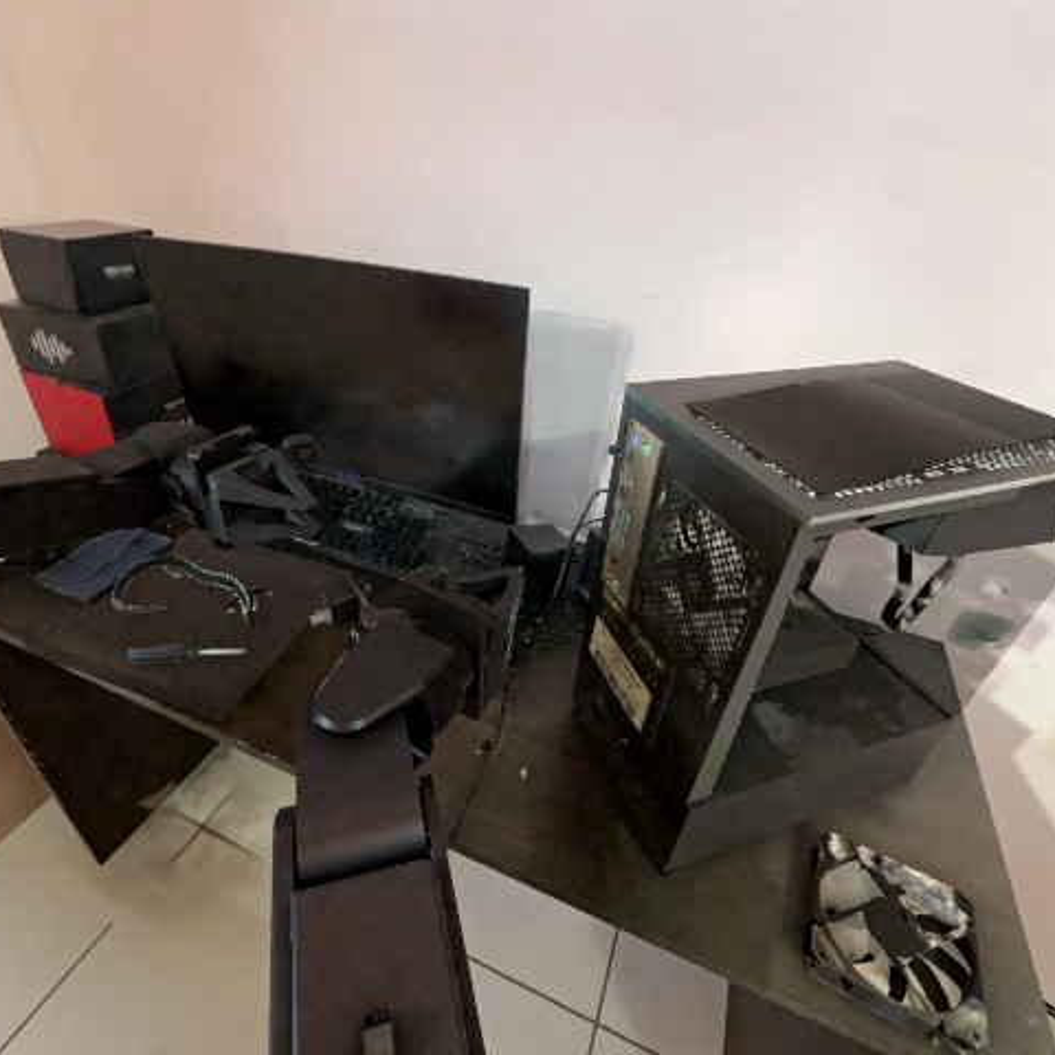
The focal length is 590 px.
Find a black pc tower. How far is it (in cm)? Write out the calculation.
Pixel: (836, 662)
Opposite edges: (828, 810), (896, 360)
Size in pixels = √((896 - 828)² + (810 - 360)²) = 455 px
Actual size ≈ 41.3 cm
Distance = focal length · actual size / size in pixels = 590 · 41.3 / 455 = 53.6 cm
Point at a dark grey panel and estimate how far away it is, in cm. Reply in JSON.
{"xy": [915, 423], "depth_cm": 40.8}
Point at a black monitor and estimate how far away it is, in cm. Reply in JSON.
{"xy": [414, 405], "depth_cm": 77.3}
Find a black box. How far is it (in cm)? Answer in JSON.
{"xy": [110, 275], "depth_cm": 84.3}
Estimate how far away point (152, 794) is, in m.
1.300
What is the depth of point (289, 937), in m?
0.244
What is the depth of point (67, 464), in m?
0.490
